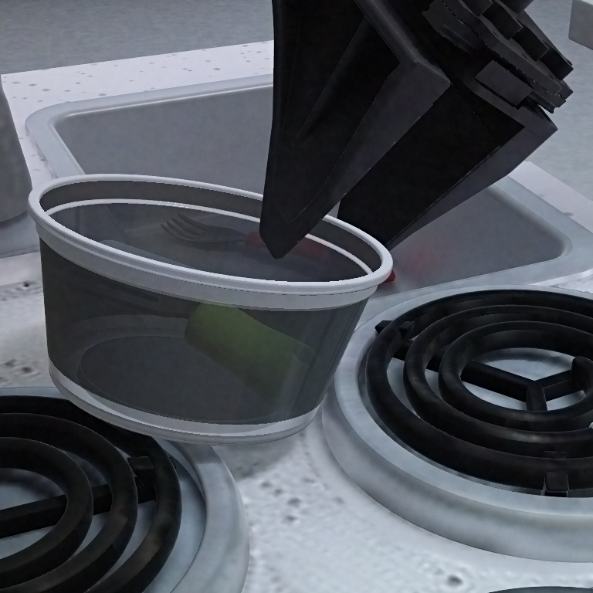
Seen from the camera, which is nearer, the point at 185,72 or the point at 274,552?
the point at 274,552

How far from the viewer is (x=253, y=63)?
2.244 ft

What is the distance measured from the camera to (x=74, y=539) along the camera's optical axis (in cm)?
29.8

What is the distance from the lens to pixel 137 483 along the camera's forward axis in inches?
12.70

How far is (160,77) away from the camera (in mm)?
663

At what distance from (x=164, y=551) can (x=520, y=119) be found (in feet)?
0.583

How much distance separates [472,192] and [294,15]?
84 mm

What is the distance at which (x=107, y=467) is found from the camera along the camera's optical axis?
0.321 metres

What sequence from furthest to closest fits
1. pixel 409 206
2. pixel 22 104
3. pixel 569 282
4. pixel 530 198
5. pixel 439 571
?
pixel 22 104 > pixel 530 198 > pixel 569 282 > pixel 409 206 > pixel 439 571

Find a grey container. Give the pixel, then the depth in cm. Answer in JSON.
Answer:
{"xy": [130, 324], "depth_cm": 31.0}

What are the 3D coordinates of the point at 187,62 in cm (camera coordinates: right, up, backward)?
(-6.3, 13.5, -68.6)

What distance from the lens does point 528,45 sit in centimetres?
36.8

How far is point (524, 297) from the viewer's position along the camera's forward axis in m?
0.403

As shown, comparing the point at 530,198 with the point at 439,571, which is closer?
the point at 439,571

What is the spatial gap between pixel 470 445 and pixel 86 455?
107mm

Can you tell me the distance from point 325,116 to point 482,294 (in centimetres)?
8.6

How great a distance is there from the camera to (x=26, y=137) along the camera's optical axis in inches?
22.99

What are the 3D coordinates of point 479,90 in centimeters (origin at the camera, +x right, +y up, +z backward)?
(5.4, 6.1, -35.1)
